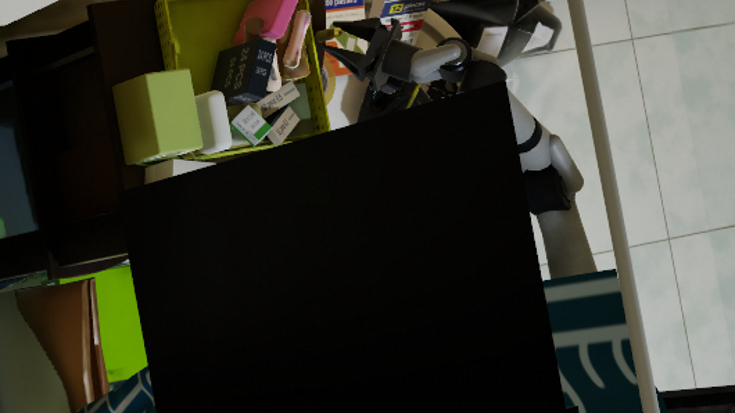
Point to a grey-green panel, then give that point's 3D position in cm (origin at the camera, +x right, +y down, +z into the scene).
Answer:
(24, 406), at (-58.0, 33.9, 490.6)

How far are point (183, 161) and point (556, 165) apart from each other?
0.658m

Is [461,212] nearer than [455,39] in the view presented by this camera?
Yes

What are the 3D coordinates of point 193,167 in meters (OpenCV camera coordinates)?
(-0.257, -0.058, 4.280)

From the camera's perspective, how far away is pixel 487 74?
4412 millimetres

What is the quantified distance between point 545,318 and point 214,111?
109.3cm

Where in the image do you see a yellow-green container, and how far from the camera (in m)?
(149, 108), 4.236 m

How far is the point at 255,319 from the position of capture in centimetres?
395.3

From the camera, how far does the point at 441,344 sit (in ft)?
11.502

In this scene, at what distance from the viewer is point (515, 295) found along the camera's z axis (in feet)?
10.946

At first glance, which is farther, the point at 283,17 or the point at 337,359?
the point at 283,17

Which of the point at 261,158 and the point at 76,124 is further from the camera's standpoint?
the point at 76,124

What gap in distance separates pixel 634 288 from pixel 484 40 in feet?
7.104

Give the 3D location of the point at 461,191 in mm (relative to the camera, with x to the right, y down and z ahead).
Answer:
(110, -17, 3410)

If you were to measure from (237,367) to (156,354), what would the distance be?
0.276 meters

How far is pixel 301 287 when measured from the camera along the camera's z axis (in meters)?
3.816

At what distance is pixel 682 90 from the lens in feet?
18.815

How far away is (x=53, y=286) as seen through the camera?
4.873 meters

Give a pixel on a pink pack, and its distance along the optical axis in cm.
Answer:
(273, 25), 432.2 cm

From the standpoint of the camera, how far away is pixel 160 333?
4245mm
